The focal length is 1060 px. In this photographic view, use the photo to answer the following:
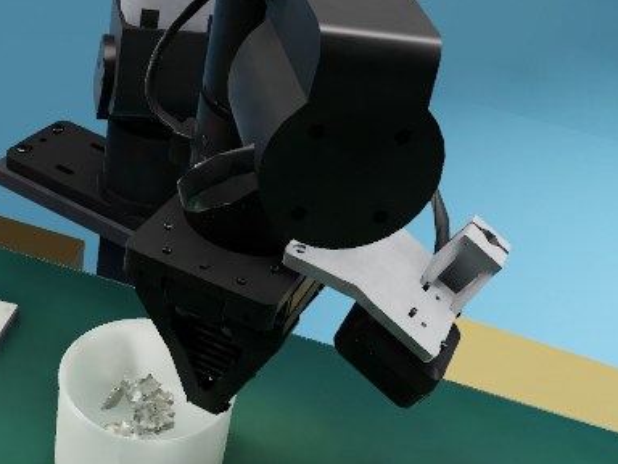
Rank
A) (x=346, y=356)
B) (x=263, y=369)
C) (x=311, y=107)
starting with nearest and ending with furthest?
(x=311, y=107)
(x=346, y=356)
(x=263, y=369)

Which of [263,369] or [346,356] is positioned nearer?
[346,356]

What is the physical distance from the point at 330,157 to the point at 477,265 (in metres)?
0.130

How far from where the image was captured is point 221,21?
0.376m

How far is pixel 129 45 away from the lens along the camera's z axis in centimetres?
60.2

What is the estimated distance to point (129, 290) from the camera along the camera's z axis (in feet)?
2.157

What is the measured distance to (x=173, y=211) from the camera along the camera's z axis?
427 millimetres

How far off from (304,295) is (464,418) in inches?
9.12

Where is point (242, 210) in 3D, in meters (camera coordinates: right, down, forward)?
(-0.025, -0.008, 0.402)

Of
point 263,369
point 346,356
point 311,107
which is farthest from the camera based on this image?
point 263,369

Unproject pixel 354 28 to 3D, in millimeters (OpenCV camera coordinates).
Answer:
(12, -56, 293)

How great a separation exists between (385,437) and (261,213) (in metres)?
0.238

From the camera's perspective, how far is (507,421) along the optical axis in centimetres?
62.9

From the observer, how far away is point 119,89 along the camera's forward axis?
2.019ft

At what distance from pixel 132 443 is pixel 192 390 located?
3.6 centimetres

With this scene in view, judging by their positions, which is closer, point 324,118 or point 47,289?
point 324,118

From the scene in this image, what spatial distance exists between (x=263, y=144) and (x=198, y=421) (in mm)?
253

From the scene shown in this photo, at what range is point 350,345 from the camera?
40.8cm

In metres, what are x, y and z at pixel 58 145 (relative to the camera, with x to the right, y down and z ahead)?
(-0.178, -0.061, 0.745)

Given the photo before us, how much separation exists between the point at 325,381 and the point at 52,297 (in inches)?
6.84

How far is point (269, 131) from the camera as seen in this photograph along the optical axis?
0.303 metres

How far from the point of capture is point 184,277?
39.7 cm

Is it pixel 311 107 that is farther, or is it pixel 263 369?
pixel 263 369
